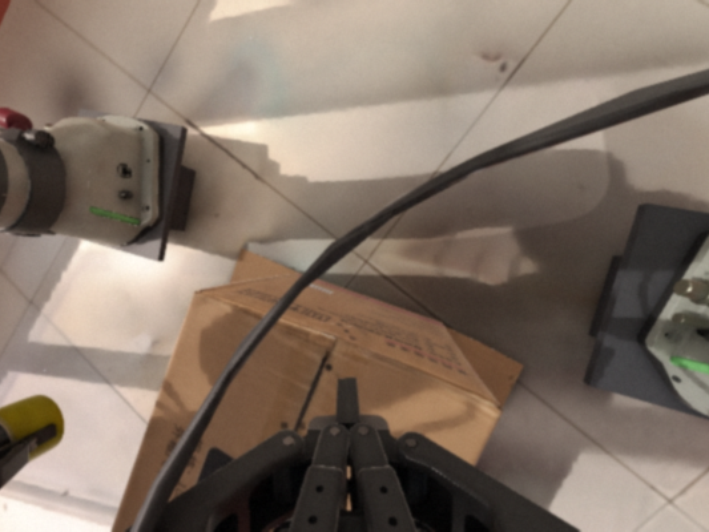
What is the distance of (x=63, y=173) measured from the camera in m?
0.324

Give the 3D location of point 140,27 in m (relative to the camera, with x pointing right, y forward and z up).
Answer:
(-0.473, 0.549, 0.521)

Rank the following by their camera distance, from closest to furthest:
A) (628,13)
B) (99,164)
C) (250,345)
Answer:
1. (250,345)
2. (99,164)
3. (628,13)

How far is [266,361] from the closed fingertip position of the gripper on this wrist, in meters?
0.103

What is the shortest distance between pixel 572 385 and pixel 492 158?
0.541 m

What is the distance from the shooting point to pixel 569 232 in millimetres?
444

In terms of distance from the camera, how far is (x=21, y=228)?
310 mm

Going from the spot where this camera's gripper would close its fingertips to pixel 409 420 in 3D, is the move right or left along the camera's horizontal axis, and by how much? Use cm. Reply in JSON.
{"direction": "right", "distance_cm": 4.7}

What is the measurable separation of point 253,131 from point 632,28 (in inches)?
25.12

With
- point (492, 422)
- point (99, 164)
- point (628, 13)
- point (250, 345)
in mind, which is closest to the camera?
point (250, 345)

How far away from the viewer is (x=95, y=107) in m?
0.572

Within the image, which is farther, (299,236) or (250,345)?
(299,236)

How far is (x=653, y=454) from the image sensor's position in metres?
0.437

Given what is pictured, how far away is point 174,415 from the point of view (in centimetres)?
24.7

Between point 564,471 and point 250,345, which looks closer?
point 250,345

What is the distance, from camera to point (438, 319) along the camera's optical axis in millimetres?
477

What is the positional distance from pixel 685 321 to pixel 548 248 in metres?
0.179

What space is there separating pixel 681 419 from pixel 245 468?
2.146 ft

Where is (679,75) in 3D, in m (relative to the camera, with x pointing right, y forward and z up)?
(0.476, 0.418, 0.282)

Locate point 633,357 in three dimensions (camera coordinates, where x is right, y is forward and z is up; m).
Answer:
(0.343, 0.347, -0.114)

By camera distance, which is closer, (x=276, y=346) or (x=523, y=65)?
(x=276, y=346)

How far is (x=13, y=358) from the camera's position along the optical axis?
631mm

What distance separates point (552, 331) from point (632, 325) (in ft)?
0.371

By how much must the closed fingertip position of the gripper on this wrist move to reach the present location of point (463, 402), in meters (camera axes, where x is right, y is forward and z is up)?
(0.087, 0.051, -0.028)

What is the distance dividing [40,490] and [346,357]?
1.035 m

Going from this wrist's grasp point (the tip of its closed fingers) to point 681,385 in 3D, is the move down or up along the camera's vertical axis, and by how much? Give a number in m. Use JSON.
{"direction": "down", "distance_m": 0.061}

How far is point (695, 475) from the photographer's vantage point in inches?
16.92
